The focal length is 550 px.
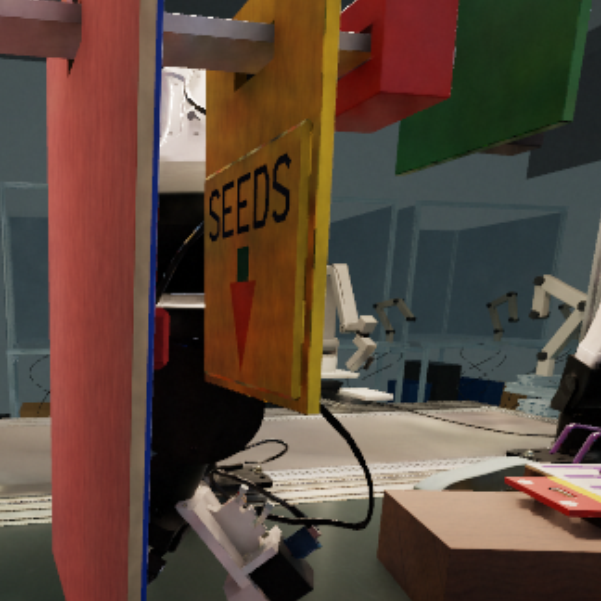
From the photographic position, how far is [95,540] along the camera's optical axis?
116mm

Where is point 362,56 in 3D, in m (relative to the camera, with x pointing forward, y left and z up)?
(0.185, -0.012, 0.064)

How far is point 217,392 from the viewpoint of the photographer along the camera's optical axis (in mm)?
232

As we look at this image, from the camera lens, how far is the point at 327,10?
14.6cm

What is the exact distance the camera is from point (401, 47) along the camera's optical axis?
7.06 inches

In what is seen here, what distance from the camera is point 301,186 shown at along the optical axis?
14.8 centimetres

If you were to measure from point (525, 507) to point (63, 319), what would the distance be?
0.475 meters

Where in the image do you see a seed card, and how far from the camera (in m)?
[255, 162], 0.168 m

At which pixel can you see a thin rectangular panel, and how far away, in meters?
(97,121), 0.120 meters

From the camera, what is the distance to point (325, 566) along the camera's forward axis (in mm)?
499

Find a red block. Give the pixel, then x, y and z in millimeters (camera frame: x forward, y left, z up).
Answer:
(409, 17), at (180, -22, 70)

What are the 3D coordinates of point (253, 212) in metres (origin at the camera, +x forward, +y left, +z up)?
(0.168, 0.016, 0.023)

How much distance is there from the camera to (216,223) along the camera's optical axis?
0.627 feet

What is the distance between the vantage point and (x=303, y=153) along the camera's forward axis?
148mm
